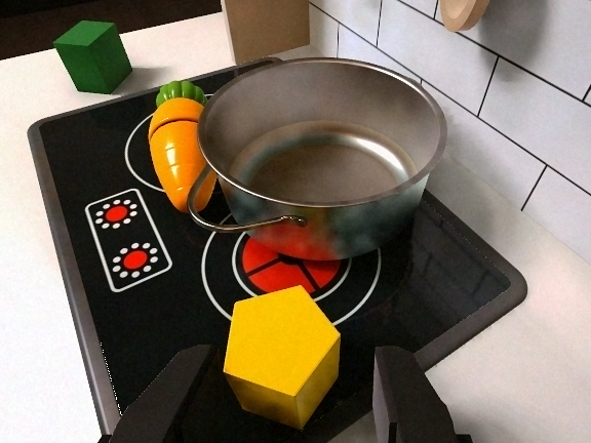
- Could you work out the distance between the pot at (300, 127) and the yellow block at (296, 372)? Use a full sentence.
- The distance from the pot at (300, 127) to the yellow block at (296, 372) is 0.175 m.
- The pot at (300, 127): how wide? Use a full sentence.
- The real width of the pot at (300, 127) is roughly 0.113 m.
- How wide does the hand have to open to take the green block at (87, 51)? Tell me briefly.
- Measured across, the green block at (87, 51) comes to 0.046 m.
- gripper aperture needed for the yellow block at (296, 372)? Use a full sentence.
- The estimated width of the yellow block at (296, 372) is 0.041 m.
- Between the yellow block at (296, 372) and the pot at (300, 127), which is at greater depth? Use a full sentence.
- Between the yellow block at (296, 372) and the pot at (300, 127), the one lying at greater depth is the pot.
